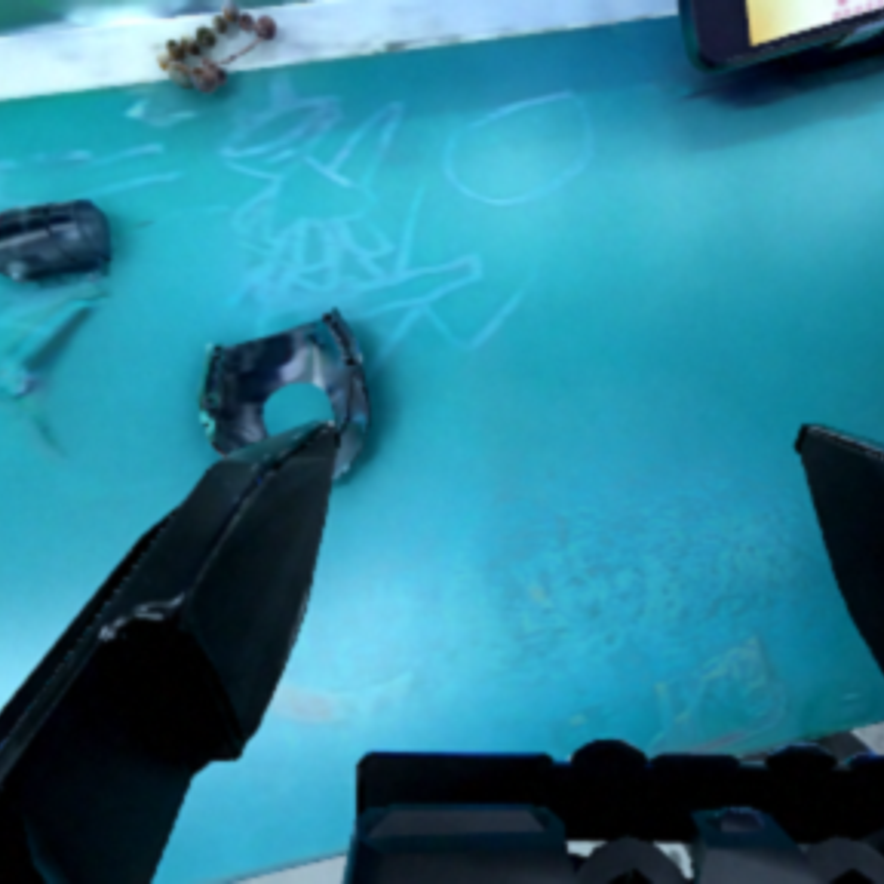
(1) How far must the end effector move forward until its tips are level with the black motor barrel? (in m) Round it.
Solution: 0.13 m
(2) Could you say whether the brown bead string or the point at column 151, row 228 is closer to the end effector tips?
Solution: The point at column 151, row 228
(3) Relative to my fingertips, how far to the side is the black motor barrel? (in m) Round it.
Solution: Left 0.17 m
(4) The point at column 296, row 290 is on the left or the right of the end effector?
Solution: Left
